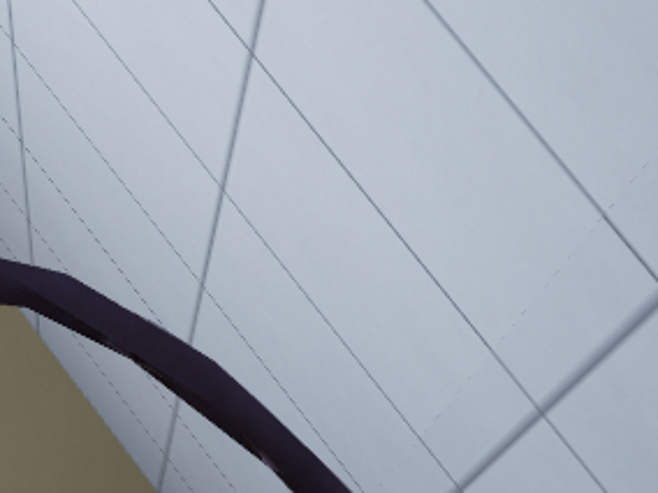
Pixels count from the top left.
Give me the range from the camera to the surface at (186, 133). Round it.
1.8 meters

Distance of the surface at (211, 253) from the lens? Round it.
2.0 meters

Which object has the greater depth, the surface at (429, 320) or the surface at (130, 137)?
the surface at (130, 137)

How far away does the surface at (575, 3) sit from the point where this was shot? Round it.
1.0 meters

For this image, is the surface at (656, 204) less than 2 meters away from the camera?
yes

